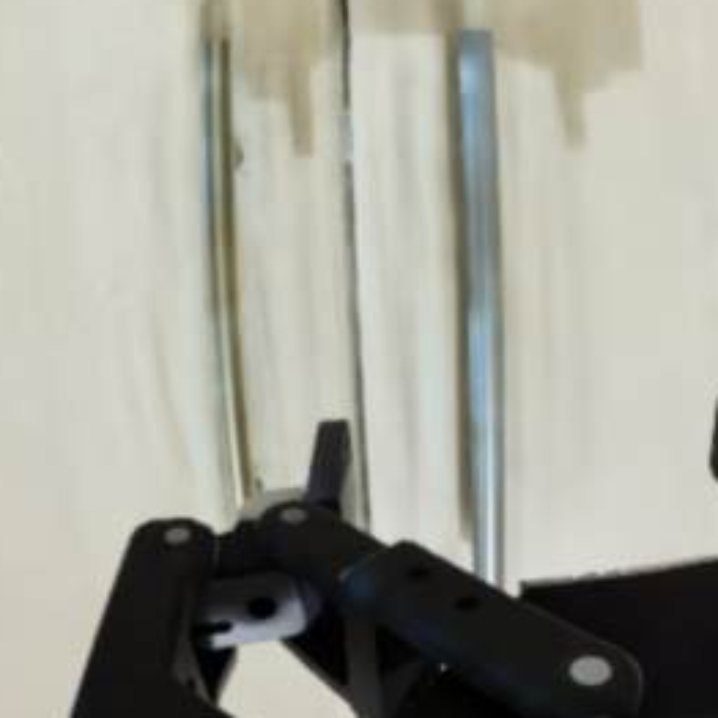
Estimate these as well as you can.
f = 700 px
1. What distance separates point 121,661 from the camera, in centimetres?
8 cm
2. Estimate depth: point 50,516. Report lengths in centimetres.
29 cm
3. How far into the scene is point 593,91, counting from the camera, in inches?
9 in
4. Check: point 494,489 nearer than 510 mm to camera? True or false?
true
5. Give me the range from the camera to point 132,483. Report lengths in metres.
0.28 m
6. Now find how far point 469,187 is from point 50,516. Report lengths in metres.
0.22 m
